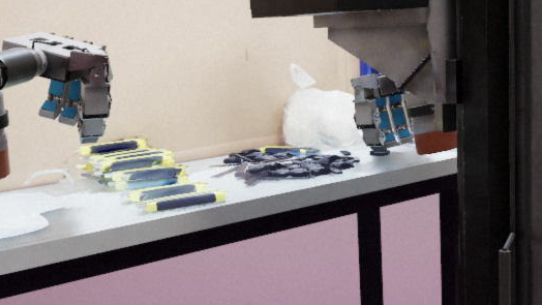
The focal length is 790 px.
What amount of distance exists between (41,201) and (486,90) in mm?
750

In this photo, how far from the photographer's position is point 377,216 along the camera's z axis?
75.81 inches

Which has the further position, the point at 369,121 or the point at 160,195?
the point at 369,121

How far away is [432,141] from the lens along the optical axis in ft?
4.055

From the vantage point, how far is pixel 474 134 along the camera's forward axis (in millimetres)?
742

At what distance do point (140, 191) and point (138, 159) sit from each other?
130 millimetres

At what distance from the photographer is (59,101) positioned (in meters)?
1.265

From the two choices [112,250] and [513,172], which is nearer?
[513,172]

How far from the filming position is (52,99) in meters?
1.261

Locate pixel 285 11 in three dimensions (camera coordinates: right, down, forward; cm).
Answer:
(1.6, -15.2, 85.4)

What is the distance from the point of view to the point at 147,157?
137.8cm

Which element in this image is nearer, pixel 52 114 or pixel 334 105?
pixel 52 114

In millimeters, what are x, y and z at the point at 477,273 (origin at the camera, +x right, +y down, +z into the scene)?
(200, 117, 762)

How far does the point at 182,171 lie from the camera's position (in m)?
1.350

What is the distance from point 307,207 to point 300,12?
0.540m

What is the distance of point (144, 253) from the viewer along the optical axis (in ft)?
3.741

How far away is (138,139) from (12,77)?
0.539 metres
